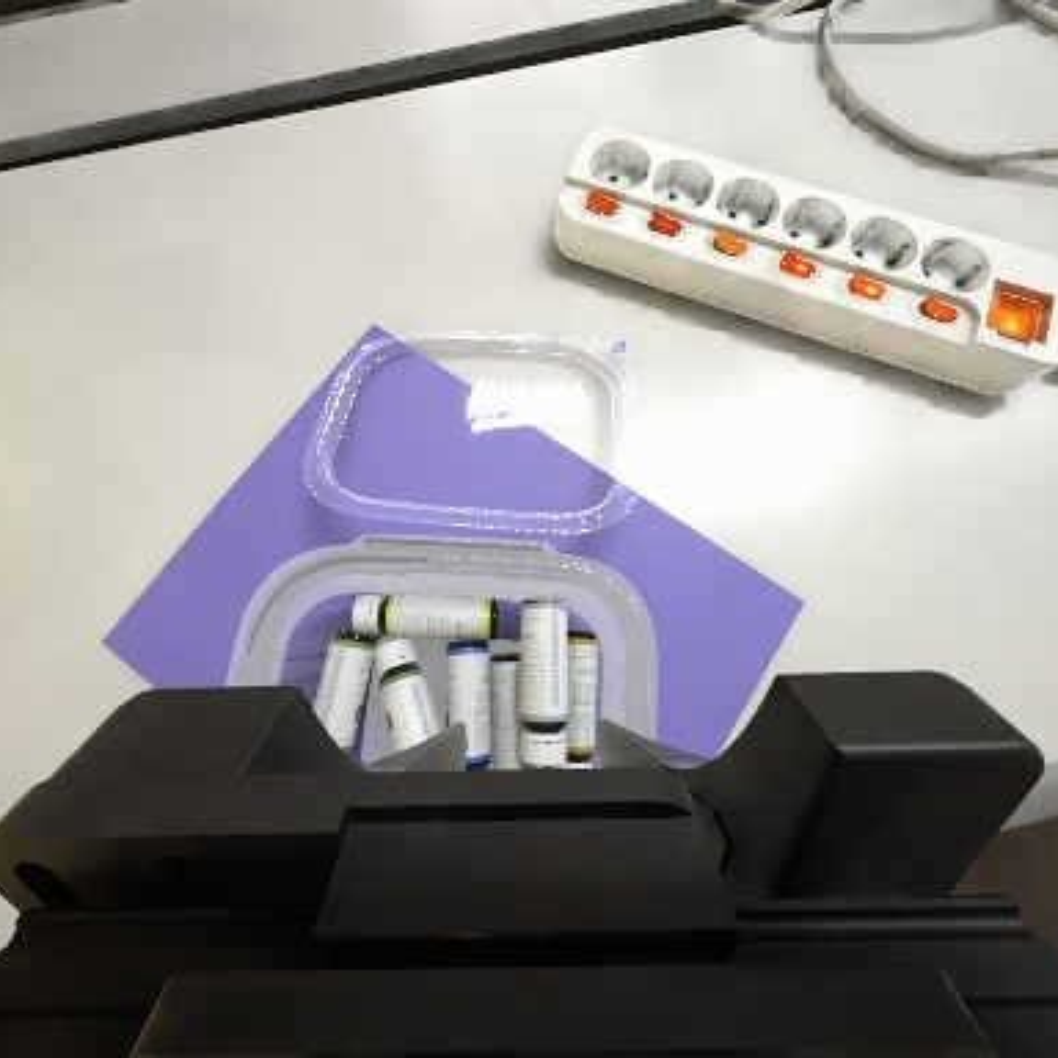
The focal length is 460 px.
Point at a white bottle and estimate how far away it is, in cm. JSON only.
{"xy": [582, 659], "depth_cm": 23.8}
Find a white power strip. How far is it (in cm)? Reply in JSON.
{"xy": [712, 254], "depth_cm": 28.2}
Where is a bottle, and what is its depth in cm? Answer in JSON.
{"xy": [541, 615], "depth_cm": 22.8}
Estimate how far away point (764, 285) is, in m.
0.279
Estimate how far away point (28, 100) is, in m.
0.371
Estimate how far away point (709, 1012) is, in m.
0.026
